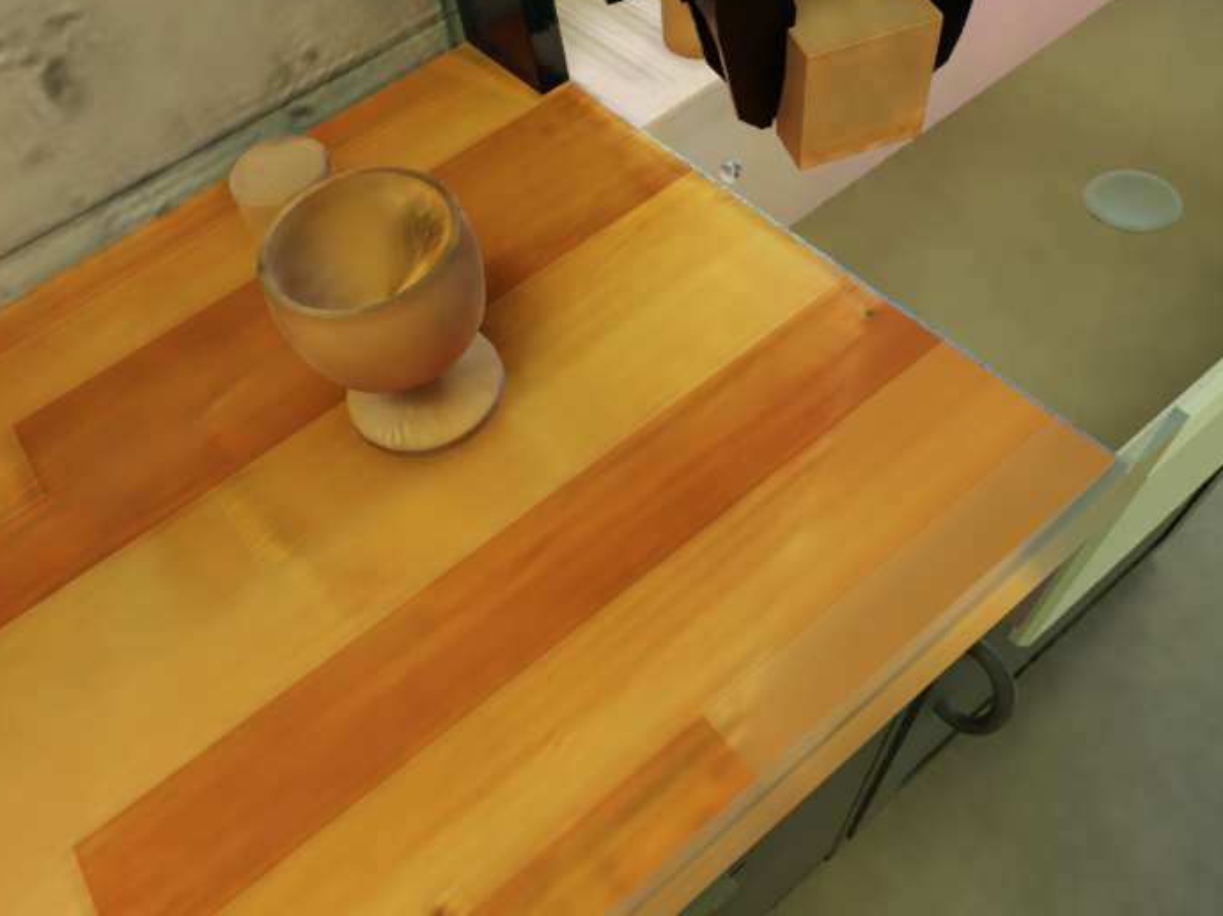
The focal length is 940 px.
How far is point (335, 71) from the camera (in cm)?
31.0
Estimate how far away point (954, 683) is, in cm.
39.9
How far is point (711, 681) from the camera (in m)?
0.191
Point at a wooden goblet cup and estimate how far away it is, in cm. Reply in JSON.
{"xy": [417, 284], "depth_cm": 18.8}
